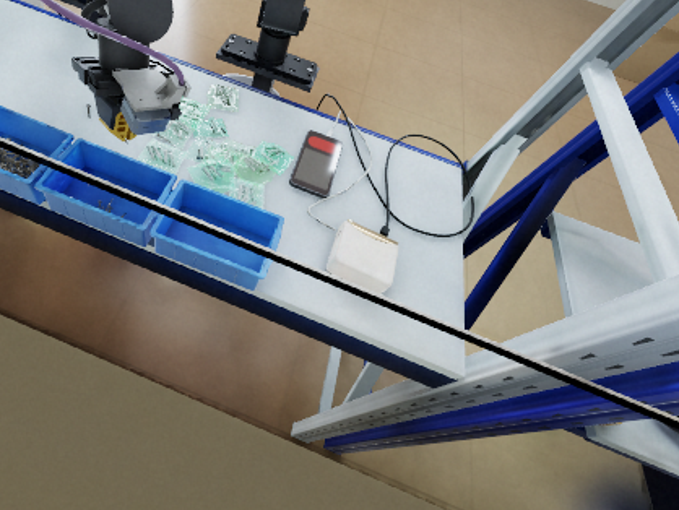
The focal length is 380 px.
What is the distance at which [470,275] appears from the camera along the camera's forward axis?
1.800m

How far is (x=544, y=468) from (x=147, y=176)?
154.1 cm

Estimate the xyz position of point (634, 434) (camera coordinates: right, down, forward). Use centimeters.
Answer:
(33.4, 21.4, 62.5)

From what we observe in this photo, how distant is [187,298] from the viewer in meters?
1.228

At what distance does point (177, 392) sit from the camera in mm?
1091

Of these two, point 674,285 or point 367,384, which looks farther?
point 367,384

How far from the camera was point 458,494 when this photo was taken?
1336 mm

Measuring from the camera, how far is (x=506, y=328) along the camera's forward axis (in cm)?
172.9

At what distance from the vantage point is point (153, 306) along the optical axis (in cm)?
116.4

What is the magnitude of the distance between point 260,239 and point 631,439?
0.523 m

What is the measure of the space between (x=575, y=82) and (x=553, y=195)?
191mm

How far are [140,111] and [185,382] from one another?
99.1 cm

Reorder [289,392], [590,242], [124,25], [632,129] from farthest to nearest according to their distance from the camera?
[289,392], [590,242], [632,129], [124,25]

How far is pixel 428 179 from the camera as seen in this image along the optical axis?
73.5 cm

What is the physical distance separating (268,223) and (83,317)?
941mm

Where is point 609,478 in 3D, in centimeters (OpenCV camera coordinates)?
(77.4, 68.6, 158.5)

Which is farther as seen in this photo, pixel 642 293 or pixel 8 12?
pixel 8 12

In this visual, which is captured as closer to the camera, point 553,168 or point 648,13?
point 648,13

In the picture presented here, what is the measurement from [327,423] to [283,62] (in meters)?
0.817

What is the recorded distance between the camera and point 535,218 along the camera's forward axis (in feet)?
2.549

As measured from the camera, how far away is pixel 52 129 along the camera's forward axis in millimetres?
409

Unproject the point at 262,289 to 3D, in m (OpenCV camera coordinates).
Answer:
(-0.116, 0.044, 0.497)

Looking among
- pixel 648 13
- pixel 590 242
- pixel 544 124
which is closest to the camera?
pixel 648 13
